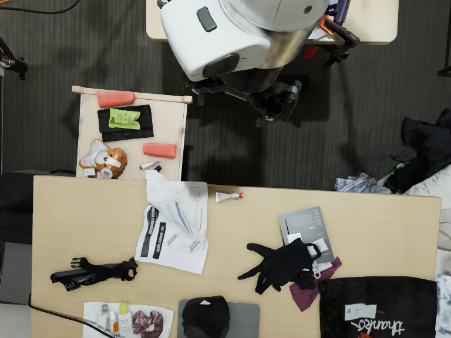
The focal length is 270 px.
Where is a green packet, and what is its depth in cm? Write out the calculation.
Location: (126, 121)
Edge pixels: (109, 117), (136, 119)
Span in pixels = √((136 - 109)² + (119 - 117)²) = 27 px
Real span ≈ 8.5 cm
Depth = focal length · real span / span in pixels = 270 · 8.5 / 27 = 85.0 cm
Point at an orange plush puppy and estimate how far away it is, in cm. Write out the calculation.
Location: (117, 161)
Edge pixels: (85, 154), (121, 169)
Span in pixels = √((121 - 85)² + (169 - 154)²) = 39 px
Real span ≈ 11.6 cm
Depth = focal length · real span / span in pixels = 270 · 11.6 / 39 = 80.3 cm
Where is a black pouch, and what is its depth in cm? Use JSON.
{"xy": [145, 129], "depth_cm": 86.8}
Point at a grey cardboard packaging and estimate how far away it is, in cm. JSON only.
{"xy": [313, 228], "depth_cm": 78.8}
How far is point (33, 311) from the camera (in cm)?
83.4
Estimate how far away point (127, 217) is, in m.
0.815
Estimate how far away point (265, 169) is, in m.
1.563
